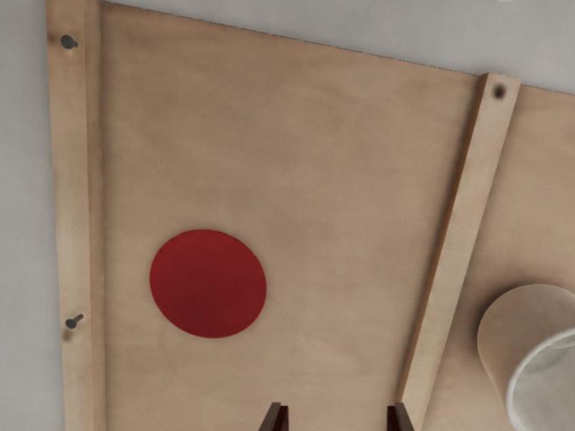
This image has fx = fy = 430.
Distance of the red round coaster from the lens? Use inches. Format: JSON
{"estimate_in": 12.8}
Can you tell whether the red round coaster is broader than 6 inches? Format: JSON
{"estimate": false}
